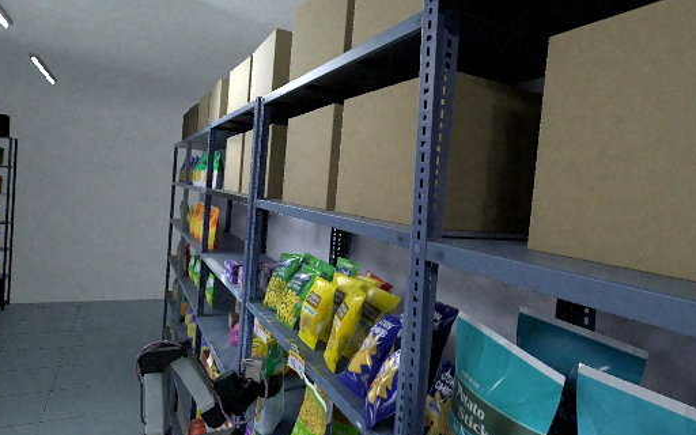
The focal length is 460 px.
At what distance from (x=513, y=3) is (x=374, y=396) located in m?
0.73

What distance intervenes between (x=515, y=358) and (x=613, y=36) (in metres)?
0.42

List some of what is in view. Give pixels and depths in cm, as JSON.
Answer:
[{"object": "yellow crisp packet", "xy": [354, 310], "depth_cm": 113.2}, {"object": "teal snack bag", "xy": [485, 434], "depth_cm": 59.2}, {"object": "blue crisp packet", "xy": [355, 374], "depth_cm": 100.3}]

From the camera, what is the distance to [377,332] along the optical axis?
104.1 cm

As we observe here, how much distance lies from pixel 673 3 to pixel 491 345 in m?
0.47

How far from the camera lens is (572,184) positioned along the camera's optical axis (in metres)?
0.57

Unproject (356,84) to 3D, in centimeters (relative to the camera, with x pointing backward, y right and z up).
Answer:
(-137.3, 3.0, 39.7)

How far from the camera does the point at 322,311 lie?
50.58 inches

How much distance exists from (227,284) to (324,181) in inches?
38.11

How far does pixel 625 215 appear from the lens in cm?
50.7

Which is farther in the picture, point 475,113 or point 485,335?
point 475,113

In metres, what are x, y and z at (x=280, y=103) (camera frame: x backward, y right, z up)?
(-1.779, -0.253, 0.436)

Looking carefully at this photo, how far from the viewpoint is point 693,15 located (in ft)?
1.48

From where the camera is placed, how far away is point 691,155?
44.7 centimetres

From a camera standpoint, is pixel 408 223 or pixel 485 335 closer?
pixel 485 335

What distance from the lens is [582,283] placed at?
43.4cm

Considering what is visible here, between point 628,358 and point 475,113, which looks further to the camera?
point 475,113

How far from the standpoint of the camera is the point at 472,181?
0.89 m
